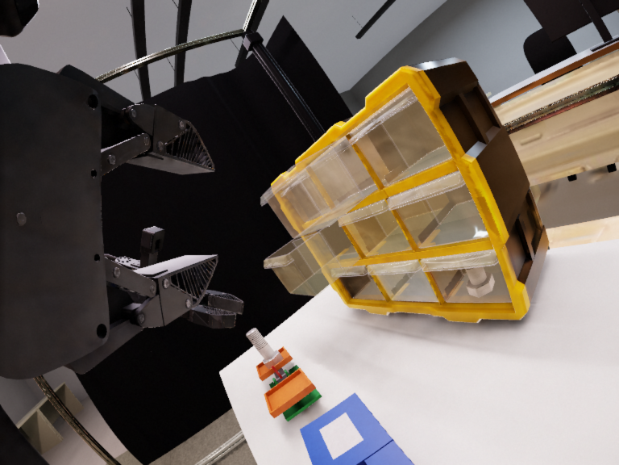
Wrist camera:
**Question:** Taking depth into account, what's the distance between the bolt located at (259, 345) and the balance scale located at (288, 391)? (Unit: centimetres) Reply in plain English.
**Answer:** Between the bolt located at (259, 345) and the balance scale located at (288, 391), the distance is 14.2 centimeters.

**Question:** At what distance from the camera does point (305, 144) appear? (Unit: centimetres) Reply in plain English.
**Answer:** The depth of point (305, 144) is 203.0 centimeters.

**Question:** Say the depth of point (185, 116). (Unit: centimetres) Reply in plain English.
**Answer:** In camera coordinates, point (185, 116) has a depth of 171.2 centimeters.

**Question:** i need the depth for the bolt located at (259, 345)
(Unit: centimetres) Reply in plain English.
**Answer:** Measured from the camera, the bolt located at (259, 345) is 48.6 centimeters away.

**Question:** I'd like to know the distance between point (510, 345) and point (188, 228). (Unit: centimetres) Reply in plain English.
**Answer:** A straight line from point (510, 345) to point (188, 228) would be 170.5 centimeters long.

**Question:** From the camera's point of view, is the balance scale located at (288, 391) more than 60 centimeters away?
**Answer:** No

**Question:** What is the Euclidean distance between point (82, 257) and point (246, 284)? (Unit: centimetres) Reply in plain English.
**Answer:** distance from point (82, 257) to point (246, 284) is roughly 173.6 centimeters

